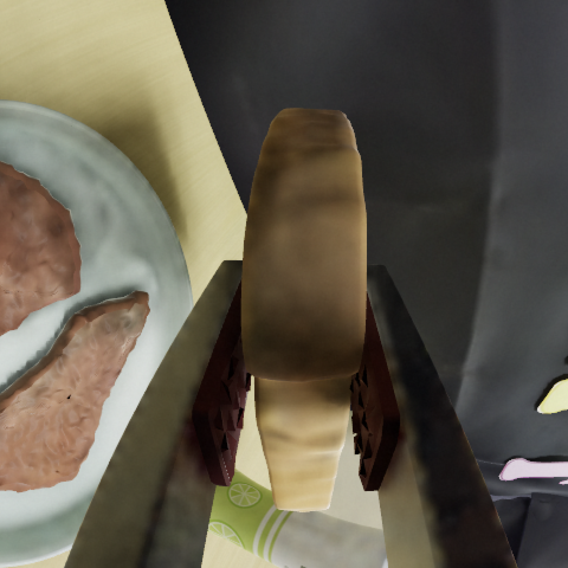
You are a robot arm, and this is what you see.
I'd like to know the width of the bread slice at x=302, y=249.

around 16 millimetres

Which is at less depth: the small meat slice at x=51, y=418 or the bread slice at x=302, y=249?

the bread slice

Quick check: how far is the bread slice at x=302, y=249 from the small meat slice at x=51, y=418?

around 161 millimetres

